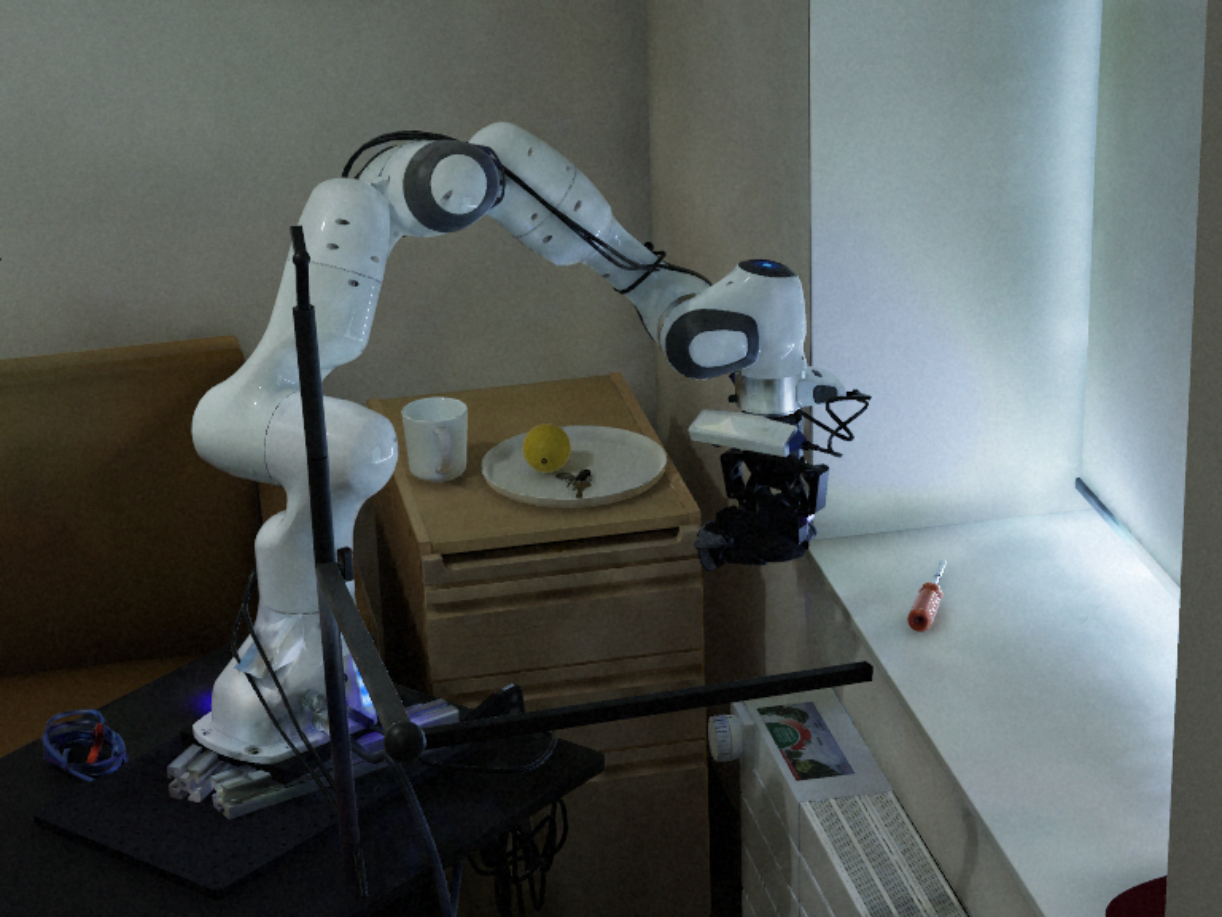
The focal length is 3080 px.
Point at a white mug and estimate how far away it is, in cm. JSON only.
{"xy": [444, 452], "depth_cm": 428.8}
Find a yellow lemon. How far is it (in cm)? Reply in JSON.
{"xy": [544, 448], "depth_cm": 432.9}
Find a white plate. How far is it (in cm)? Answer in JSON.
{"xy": [637, 456], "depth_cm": 441.3}
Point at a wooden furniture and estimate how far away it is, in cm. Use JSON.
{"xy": [595, 548], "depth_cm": 422.2}
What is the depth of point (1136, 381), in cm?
382.2
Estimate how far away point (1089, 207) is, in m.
3.944
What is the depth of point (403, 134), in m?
3.507
